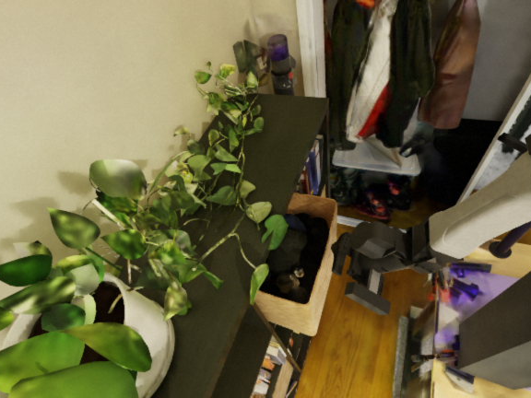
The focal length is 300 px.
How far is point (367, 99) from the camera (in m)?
1.459
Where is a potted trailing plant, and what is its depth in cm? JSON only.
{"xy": [94, 353], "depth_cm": 49.2}
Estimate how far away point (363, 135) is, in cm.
168.2
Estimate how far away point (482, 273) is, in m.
1.059
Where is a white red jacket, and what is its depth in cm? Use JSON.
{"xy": [368, 118], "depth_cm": 158.4}
